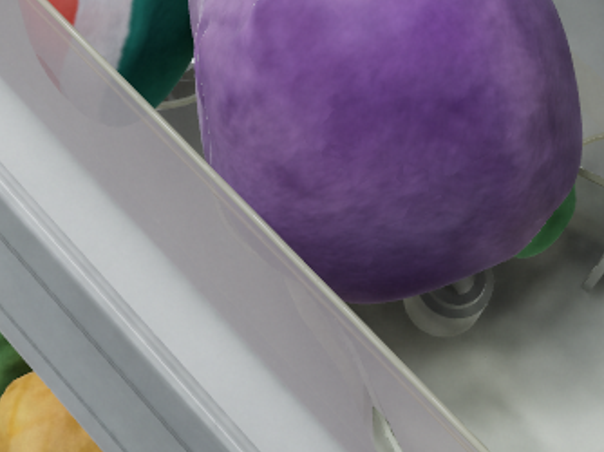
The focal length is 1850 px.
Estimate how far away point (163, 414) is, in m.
0.31
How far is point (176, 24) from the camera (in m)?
0.36
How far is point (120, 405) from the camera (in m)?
0.33
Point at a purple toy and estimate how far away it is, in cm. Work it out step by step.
Pixel: (453, 46)
Endpoints: (195, 94), (567, 41)
Size in pixels = √((567 - 195)² + (94 - 41)²) = 376 px
Real size ≈ 6.4 cm
Depth = focal length · real size / size in pixels = 1850 · 6.4 / 376 = 31.5 cm
